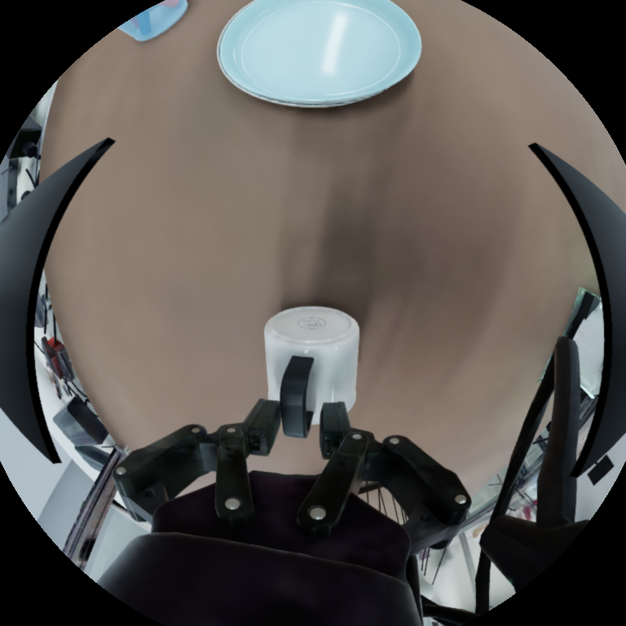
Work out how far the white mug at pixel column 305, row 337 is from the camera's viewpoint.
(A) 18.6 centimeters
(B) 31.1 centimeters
A
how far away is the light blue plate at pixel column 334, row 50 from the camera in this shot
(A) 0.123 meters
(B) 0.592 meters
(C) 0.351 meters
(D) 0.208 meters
A
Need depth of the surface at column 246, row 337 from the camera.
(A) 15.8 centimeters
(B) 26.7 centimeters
B
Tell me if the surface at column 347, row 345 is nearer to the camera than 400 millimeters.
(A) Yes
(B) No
A
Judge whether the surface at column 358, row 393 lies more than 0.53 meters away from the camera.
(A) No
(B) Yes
A
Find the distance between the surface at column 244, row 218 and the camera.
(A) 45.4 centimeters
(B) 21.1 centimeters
B
